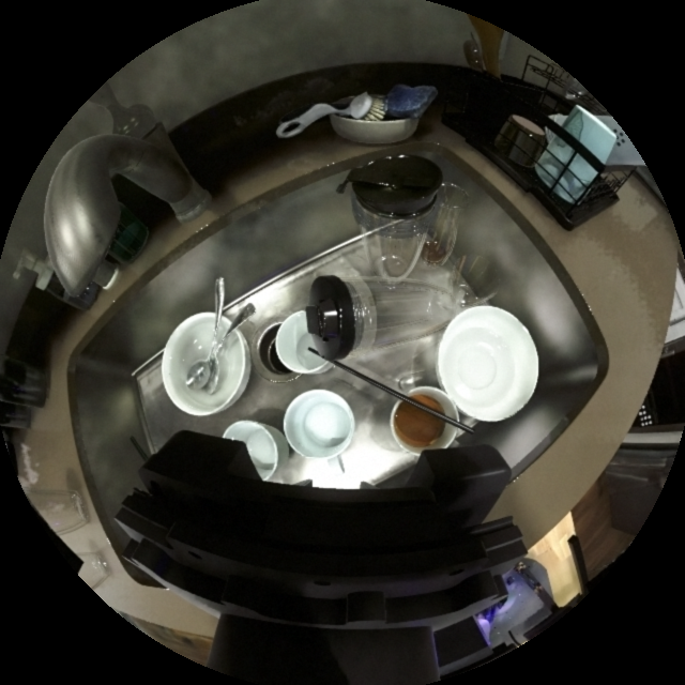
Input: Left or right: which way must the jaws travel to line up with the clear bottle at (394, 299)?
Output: right
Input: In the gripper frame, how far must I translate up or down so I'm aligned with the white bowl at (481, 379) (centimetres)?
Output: down by 1.6 centimetres
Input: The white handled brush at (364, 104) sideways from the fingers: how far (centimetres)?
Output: right by 2.9 centimetres
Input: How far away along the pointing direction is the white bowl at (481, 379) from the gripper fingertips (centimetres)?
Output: about 19.1 centimetres
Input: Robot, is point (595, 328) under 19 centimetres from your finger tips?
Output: no
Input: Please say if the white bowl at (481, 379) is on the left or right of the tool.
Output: right
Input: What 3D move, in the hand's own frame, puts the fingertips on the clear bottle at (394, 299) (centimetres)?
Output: right by 5.8 centimetres; up by 10.1 centimetres; forward by 15.6 centimetres
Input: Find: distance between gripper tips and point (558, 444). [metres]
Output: about 0.204 metres
